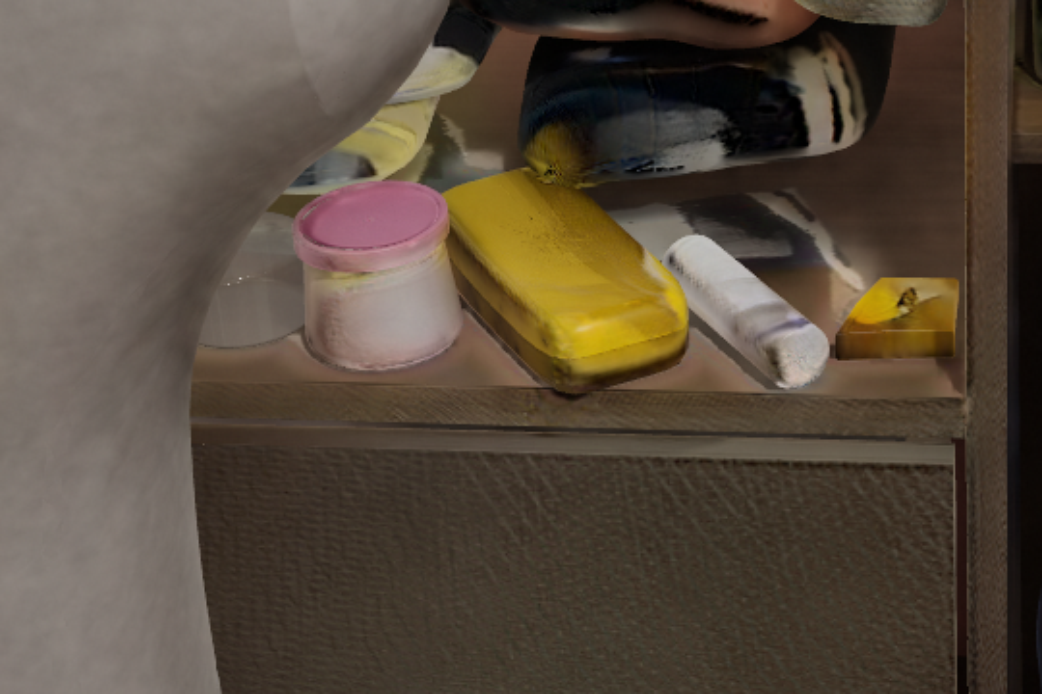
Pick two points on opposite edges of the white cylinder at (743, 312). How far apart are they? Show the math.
True size ≈ 2.9 cm
Edges: (722, 337), (766, 285)
Apparent size = √((766 − 722)² + (337 − 285)²) = 68 px
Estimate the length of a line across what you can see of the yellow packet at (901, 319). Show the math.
True size ≈ 4.5 cm
Edges: (847, 319), (955, 319)
Apparent size = 955 − 847 = 108 px
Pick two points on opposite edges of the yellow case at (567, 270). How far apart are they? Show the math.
True size ≈ 7.6 cm
Edges: (500, 339), (617, 221)
Apparent size = √((617 − 500)² + (339 − 221)²) = 166 px
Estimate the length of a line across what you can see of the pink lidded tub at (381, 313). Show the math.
True size ≈ 6.7 cm
Edges: (305, 321), (458, 300)
Apparent size = √((458 − 305)² + (321 − 300)²) = 154 px
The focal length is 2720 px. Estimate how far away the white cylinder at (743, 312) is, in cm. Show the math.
Distance from the camera = focal length × true size ÷ apparent size = 2720 × 2.9 ÷ 68 = 116.0 cm
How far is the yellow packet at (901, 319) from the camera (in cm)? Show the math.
Distance from the camera = focal length × true size ÷ apparent size = 2720 × 4.5 ÷ 108 = 113.3 cm
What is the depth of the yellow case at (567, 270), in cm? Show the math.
Distance from the camera = focal length × true size ÷ apparent size = 2720 × 7.6 ÷ 166 = 124.5 cm
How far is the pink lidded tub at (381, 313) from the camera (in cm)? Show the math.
Distance from the camera = focal length × true size ÷ apparent size = 2720 × 6.7 ÷ 154 = 118.3 cm
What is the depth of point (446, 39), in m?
1.234
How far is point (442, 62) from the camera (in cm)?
123.1
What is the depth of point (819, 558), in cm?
115.5
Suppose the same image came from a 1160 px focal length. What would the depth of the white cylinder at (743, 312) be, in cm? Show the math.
Distance from the camera = focal length × true size ÷ apparent size = 1160 × 2.9 ÷ 68 = 49.5 cm
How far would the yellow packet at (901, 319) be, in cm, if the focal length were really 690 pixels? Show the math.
Distance from the camera = focal length × true size ÷ apparent size = 690 × 4.5 ÷ 108 = 28.8 cm
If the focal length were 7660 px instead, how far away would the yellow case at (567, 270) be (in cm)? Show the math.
Distance from the camera = focal length × true size ÷ apparent size = 7660 × 7.6 ÷ 166 = 350.7 cm
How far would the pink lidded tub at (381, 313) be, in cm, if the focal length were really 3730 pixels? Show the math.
Distance from the camera = focal length × true size ÷ apparent size = 3730 × 6.7 ÷ 154 = 162.3 cm
